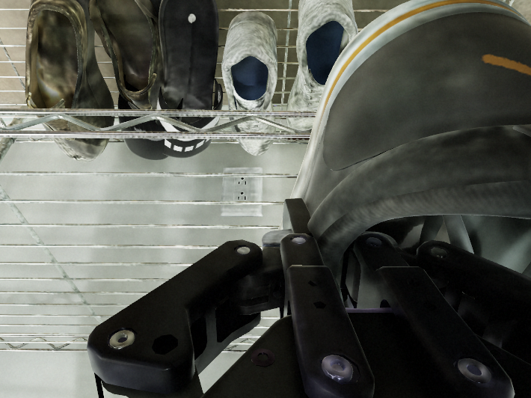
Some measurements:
(1) How far must I push the gripper forward so the fingertips line up with the metal wire shoe rack seen at (108, 132) (mm)? Format: JSON
Solution: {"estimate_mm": 70}
(2) Relative to the gripper, how far over to the left or right is the metal wire shoe rack seen at (108, 132) (mm)? Format: JSON Count right as positive.
Solution: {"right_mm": -110}
(3) how about the metal wire shoe rack seen at (108, 132), up or down from the tool axis in the gripper cam? Format: JSON
Solution: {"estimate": "up"}
